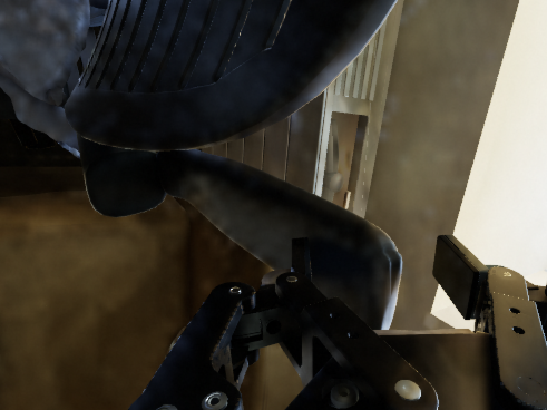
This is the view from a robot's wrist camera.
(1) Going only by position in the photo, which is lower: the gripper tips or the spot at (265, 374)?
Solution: the spot at (265, 374)
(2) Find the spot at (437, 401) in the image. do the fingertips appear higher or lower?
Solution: higher
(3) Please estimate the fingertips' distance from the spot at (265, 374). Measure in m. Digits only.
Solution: 0.362
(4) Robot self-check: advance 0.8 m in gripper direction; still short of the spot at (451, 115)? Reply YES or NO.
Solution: NO
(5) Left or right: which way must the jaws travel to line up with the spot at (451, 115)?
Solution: right
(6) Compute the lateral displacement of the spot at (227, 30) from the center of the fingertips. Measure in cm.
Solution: left 7.0
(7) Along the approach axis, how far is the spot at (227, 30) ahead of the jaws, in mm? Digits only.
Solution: 50
